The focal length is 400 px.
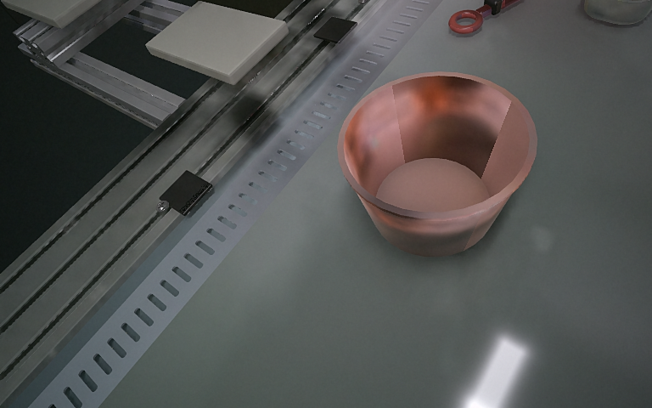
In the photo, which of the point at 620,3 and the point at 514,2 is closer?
the point at 620,3

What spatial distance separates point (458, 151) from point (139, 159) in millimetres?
254

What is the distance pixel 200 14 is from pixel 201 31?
3.1 cm

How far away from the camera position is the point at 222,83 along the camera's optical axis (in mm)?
373

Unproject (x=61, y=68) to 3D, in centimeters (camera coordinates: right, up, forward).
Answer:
(-28.6, 14.6, 43.6)

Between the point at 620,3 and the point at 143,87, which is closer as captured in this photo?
the point at 620,3

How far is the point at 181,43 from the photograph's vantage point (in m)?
0.369

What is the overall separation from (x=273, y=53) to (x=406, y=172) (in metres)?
0.191

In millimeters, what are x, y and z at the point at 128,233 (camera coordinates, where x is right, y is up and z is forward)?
(-141, -21, 288)

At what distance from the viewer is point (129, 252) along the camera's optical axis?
27.9 cm

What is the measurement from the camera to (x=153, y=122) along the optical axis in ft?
1.276

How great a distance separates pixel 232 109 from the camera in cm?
33.9

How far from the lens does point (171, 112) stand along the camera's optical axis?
369 mm

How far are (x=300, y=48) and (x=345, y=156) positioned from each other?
204mm

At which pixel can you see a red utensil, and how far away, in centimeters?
[495,6], 32.2 centimeters

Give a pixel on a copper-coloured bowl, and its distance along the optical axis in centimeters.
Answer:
(443, 174), 25.1 centimeters

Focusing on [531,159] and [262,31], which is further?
[262,31]

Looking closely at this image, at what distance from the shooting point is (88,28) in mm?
451

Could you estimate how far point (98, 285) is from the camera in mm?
269
